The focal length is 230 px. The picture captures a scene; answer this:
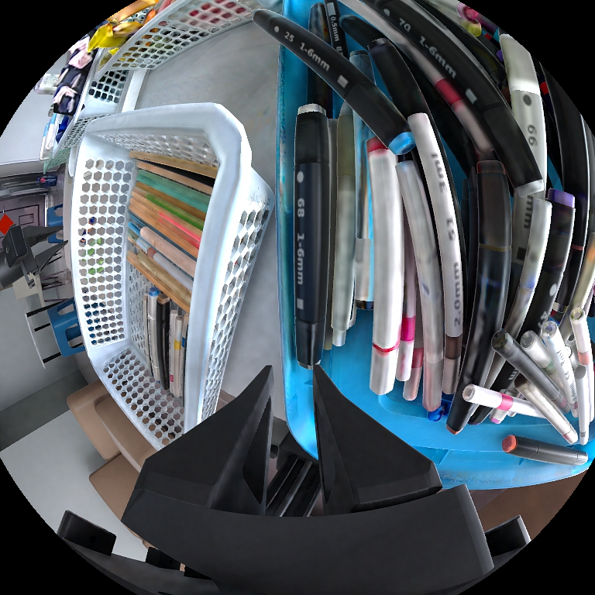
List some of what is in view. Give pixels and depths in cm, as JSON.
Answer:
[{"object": "thick black marker", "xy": [309, 235], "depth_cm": 11.2}, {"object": "white marker", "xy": [438, 195], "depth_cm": 7.3}, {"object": "white basket", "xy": [241, 186], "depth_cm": 6.8}, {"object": "whitish marker", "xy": [431, 304], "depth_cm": 9.6}]

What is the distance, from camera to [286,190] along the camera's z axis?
0.397 feet

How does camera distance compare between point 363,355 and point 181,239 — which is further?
point 181,239

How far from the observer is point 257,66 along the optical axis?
0.387 feet

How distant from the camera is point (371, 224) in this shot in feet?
0.33

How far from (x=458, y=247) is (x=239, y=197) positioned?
0.282 ft

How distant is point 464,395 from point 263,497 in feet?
0.34

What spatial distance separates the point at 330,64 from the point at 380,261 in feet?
0.32

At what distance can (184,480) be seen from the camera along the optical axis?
1.25 inches

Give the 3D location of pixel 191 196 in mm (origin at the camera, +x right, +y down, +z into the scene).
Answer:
(-85, -82, 162)

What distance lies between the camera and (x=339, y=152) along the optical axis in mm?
101

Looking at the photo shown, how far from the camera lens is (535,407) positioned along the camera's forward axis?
3.17 inches

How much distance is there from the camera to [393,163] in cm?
8.3

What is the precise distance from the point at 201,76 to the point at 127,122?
0.392ft

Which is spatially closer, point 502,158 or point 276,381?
point 502,158

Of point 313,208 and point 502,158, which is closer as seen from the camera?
point 502,158

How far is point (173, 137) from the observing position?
89 millimetres

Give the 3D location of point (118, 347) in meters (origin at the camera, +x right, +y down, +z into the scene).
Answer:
(-0.289, 0.081, 0.294)
